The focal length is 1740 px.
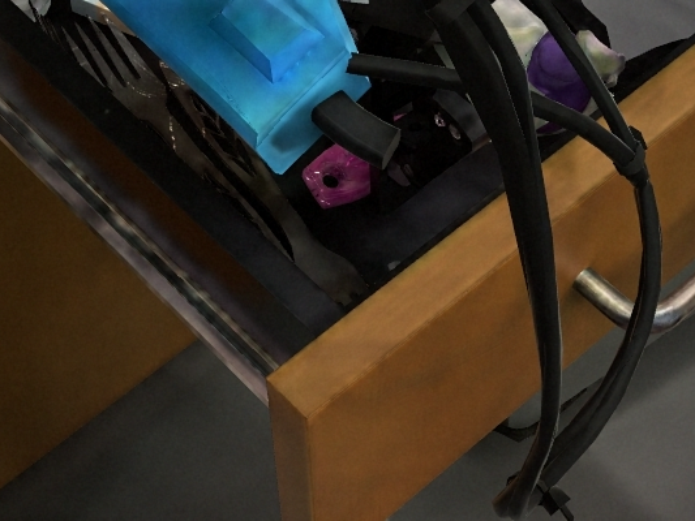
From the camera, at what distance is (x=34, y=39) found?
2.041 feet

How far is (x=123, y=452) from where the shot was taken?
55.47 inches

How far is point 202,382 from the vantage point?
56.89 inches

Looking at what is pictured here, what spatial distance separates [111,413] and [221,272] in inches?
33.98

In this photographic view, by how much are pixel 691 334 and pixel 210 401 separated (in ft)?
1.338

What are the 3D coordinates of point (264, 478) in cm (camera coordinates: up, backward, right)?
(-17.5, -139.5, -6.7)

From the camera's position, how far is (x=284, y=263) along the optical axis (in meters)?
0.568

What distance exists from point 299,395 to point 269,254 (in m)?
0.070

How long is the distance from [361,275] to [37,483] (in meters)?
0.810

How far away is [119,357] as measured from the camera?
129.0 centimetres

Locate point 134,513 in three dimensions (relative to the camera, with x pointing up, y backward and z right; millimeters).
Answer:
(-201, -1378, -169)

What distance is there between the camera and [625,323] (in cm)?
58.6

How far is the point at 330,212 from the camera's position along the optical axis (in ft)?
2.168

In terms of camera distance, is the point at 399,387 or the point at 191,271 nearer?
the point at 399,387

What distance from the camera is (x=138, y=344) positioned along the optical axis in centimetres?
129.8

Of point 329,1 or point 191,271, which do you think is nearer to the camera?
point 329,1

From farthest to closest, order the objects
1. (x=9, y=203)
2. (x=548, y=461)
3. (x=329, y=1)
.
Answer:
(x=9, y=203), (x=548, y=461), (x=329, y=1)
